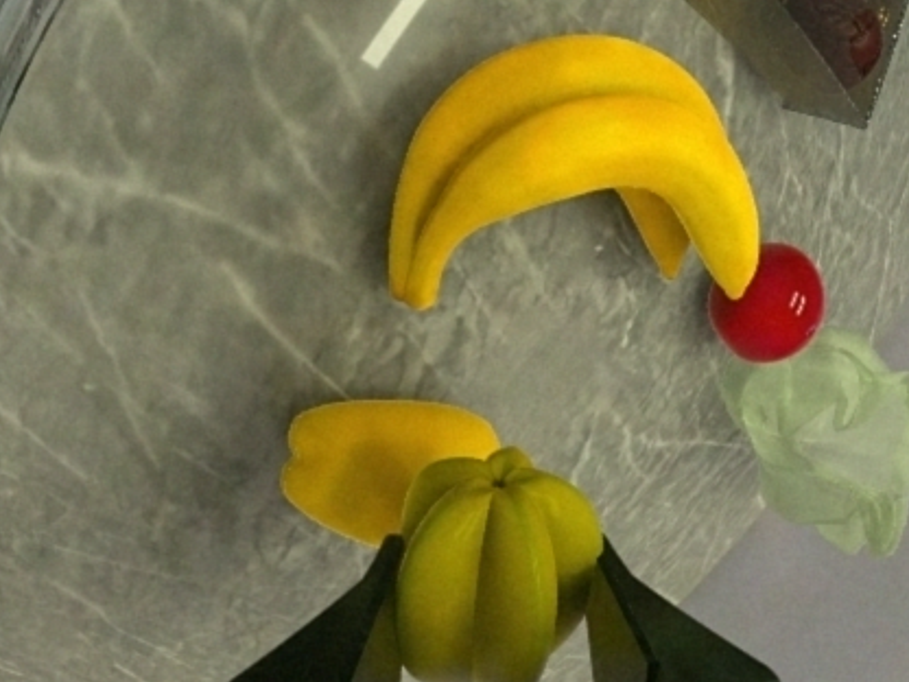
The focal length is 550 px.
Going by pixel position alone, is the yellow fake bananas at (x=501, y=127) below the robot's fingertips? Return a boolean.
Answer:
false
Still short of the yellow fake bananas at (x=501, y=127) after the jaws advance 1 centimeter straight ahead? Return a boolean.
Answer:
true
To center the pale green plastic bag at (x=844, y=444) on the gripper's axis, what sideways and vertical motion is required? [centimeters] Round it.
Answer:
right 27 centimeters / down 4 centimeters
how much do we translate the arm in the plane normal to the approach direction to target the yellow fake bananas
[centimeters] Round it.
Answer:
right 0 centimeters / up 13 centimeters
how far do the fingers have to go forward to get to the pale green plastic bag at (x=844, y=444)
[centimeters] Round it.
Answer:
19 centimeters
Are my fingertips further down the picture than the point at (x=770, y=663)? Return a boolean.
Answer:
false
